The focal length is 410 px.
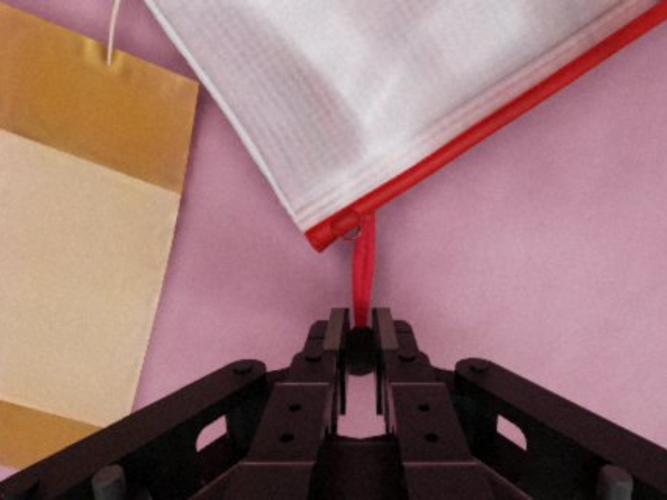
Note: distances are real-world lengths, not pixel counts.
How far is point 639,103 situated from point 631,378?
12.4 centimetres

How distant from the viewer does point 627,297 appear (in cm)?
16.9

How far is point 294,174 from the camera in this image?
0.141m

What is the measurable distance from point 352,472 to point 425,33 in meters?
0.124

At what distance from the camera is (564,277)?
0.168 metres

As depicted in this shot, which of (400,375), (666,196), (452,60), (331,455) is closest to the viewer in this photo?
(331,455)

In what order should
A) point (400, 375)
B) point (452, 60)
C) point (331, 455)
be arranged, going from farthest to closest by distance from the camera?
point (452, 60), point (400, 375), point (331, 455)

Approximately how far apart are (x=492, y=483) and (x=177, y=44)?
0.147 m

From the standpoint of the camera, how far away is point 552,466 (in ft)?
0.269

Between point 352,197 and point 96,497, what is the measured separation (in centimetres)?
10.1

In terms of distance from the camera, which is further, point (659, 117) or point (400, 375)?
point (659, 117)

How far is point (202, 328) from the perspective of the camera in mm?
184

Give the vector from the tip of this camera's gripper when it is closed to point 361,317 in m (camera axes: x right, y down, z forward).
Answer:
(0.000, -0.008, 0.002)

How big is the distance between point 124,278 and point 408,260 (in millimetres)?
118

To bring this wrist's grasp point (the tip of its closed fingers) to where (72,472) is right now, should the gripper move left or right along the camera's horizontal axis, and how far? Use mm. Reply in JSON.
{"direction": "left", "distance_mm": 57}

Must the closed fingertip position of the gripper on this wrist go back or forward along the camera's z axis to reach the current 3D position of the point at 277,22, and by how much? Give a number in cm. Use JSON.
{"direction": "back", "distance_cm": 1.9}

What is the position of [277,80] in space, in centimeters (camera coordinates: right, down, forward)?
(-1.8, -5.6, 13.7)

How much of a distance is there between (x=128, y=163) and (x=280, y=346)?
3.78 inches

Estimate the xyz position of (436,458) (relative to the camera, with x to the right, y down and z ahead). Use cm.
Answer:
(1.7, 3.5, 6.8)

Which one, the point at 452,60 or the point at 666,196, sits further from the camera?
the point at 666,196

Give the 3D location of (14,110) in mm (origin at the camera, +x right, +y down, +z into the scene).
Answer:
(-113, -50, 152)

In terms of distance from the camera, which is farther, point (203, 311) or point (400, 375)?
point (203, 311)

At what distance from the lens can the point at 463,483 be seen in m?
0.059

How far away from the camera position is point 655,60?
0.453ft

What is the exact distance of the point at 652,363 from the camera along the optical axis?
0.590 feet

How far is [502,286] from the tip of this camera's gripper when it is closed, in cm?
6.7

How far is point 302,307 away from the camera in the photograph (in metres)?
0.178
